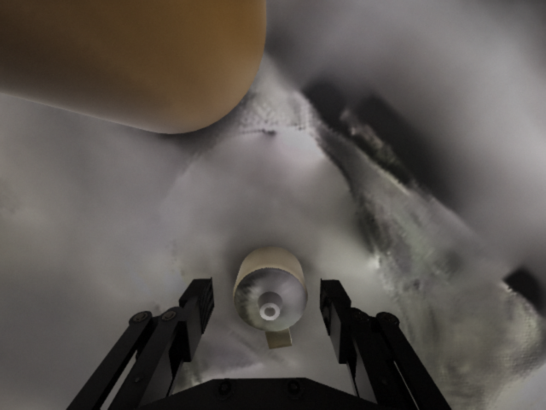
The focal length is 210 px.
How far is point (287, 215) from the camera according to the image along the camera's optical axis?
0.116 meters

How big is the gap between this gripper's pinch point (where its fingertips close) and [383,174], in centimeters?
8.6

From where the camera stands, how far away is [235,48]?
0.061 m

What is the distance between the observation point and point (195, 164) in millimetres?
111

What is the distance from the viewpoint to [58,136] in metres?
0.108

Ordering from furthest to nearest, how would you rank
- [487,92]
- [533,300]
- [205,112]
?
1. [533,300]
2. [487,92]
3. [205,112]

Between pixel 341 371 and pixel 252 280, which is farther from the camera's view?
pixel 341 371

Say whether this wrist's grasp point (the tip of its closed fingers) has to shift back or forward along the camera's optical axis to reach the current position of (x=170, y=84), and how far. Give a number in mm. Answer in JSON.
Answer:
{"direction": "back", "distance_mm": 56}

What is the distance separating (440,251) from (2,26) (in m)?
0.166

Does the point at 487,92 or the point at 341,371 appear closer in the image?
the point at 487,92

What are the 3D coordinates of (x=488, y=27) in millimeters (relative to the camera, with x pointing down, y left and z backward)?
(-81, -99, -97)

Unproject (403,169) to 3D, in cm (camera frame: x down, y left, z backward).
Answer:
(-1.9, -6.9, -11.1)

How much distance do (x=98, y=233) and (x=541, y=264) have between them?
0.253m

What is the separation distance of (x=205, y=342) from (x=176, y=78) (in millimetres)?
146

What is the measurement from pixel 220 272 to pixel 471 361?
17.0cm

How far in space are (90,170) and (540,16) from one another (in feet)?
0.752

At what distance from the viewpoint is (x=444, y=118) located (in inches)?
4.15

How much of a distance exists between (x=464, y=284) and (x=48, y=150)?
0.795 ft

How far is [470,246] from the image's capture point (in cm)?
11.9

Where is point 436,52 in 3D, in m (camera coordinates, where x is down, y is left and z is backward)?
(-0.072, -0.077, -0.099)

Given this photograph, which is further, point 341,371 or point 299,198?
point 341,371

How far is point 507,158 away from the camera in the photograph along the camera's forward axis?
0.358ft

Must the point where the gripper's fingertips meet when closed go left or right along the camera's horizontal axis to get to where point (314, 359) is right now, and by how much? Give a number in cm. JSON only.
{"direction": "right", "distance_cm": 3.0}

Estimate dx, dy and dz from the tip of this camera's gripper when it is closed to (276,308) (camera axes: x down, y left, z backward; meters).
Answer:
(0.002, -0.005, 0.014)

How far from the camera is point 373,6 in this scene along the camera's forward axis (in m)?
0.096

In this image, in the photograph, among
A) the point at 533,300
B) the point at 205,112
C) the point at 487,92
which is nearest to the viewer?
the point at 205,112

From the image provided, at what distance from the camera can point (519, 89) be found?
0.102 metres
